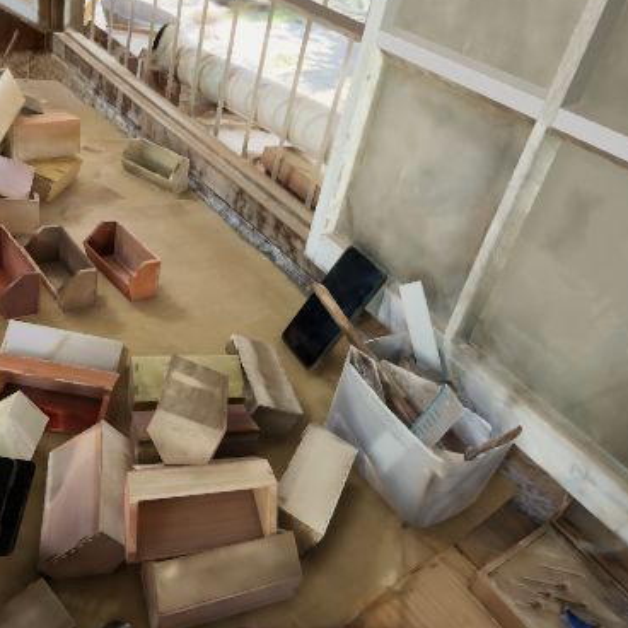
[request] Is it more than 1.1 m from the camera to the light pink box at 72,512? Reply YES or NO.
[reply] NO
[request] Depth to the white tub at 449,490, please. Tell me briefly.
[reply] Depth: 0.603 m.
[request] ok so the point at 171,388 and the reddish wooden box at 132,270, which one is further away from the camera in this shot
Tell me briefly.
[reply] The reddish wooden box at 132,270, it's more distant.
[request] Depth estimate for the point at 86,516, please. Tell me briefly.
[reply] I'd estimate 0.511 m.
